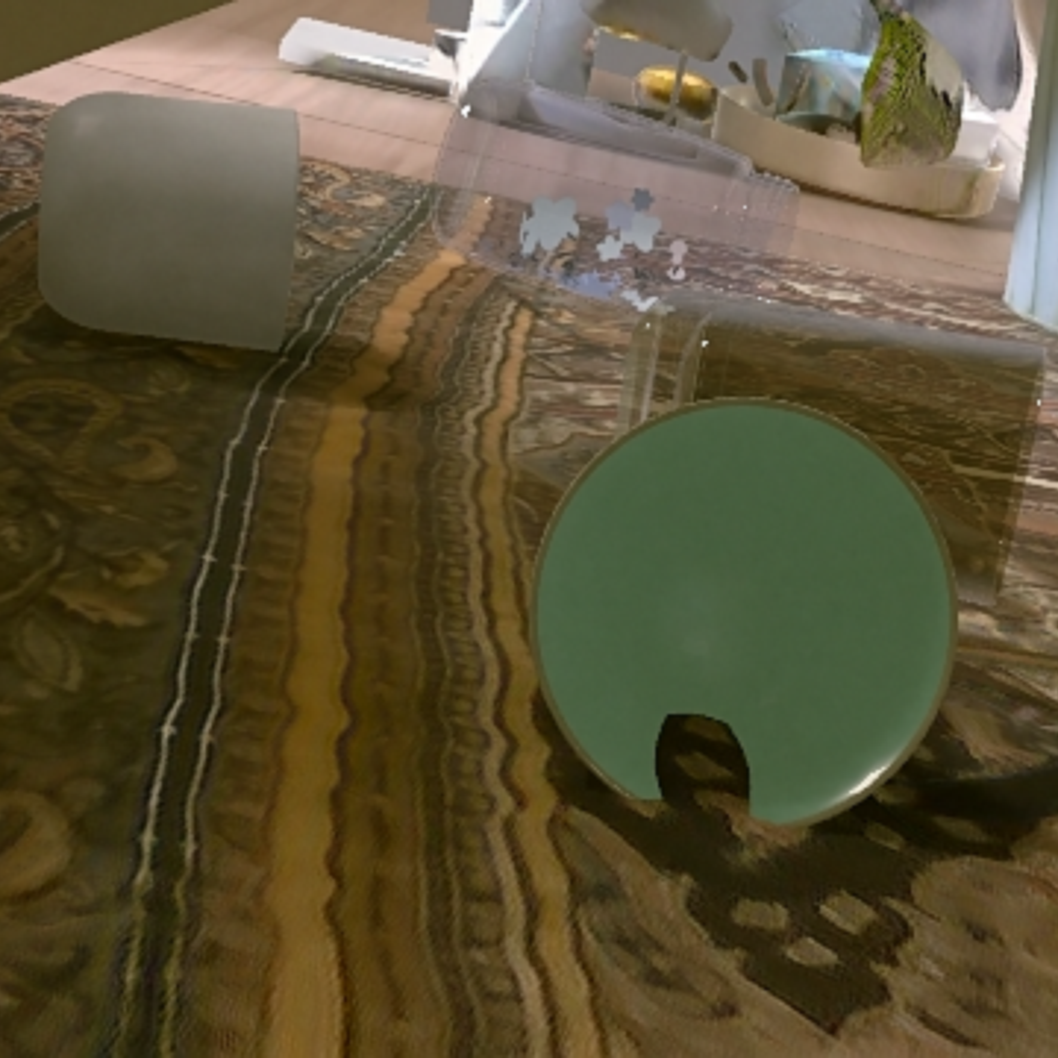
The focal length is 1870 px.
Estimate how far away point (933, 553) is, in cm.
36.3
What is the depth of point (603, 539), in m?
0.37
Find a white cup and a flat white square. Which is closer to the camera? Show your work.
White cup: at (148, 218), depth: about 50.4 cm
Flat white square: at (321, 42), depth: about 110.9 cm
Comparison: 50.4 < 110.9
Closer: white cup
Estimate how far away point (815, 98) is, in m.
1.17
